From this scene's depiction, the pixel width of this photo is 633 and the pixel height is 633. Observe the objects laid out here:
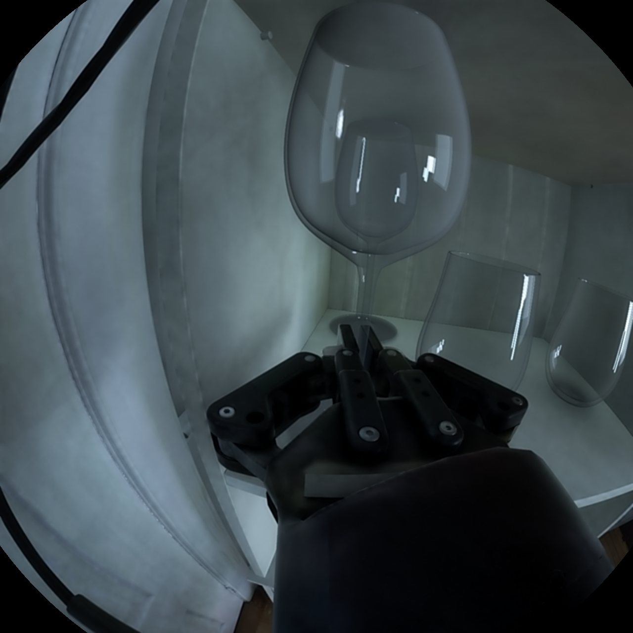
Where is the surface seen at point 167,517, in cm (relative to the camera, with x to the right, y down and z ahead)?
(-22.2, 30.0, 28.1)

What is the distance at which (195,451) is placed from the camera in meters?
0.384

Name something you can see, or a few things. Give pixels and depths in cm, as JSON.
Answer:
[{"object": "clear stemless glass", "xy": [600, 336], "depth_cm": 13.2}, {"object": "clear wine glass", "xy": [376, 67], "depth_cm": 6.4}]

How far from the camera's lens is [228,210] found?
4.14 inches

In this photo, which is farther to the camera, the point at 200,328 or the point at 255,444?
the point at 200,328

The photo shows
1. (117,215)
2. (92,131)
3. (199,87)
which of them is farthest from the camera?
(117,215)

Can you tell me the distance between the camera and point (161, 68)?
0.187 metres

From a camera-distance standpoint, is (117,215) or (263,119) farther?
(117,215)

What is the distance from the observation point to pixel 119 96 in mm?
142

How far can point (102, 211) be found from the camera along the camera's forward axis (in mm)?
176

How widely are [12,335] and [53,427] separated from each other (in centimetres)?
9.0

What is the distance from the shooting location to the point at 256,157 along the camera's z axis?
11.8 cm

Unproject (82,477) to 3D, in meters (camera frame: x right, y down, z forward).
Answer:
(-0.237, 0.164, 0.164)

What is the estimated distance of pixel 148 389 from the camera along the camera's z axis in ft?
0.872

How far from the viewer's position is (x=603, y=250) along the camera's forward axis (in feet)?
0.591

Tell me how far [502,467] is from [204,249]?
0.109 meters

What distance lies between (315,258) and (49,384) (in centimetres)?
28.6

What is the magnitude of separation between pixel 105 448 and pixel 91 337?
12.9 cm
